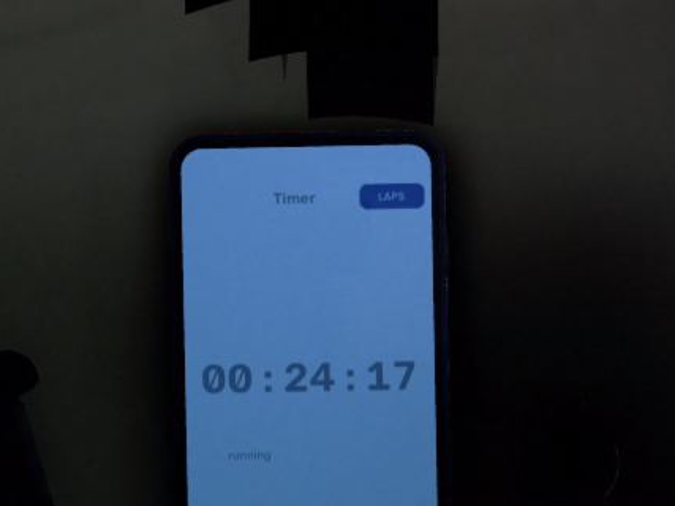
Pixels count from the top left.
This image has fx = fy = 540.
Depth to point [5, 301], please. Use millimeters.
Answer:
Approximately 165 millimeters
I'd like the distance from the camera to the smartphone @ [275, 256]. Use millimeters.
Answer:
Approximately 152 millimeters
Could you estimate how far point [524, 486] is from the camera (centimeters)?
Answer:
Approximately 11.3 centimeters
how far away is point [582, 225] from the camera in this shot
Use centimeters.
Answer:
Approximately 16.0 centimeters
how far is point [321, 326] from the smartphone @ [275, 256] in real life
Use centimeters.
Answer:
Approximately 2.3 centimeters
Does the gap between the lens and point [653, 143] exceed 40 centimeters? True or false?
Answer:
False
